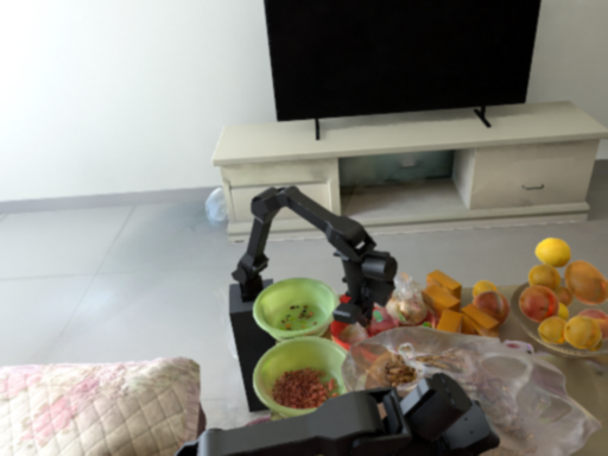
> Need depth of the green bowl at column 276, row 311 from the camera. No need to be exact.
5 ft
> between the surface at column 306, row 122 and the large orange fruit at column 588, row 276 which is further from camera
the surface at column 306, row 122
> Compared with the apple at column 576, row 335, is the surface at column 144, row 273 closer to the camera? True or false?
false
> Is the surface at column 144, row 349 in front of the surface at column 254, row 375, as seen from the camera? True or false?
false
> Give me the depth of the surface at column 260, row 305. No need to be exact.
5 ft
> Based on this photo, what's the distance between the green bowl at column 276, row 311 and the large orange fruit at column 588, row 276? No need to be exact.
3 ft
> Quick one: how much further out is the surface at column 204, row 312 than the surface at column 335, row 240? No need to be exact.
3 ft
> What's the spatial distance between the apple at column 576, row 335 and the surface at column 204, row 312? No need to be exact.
5 ft
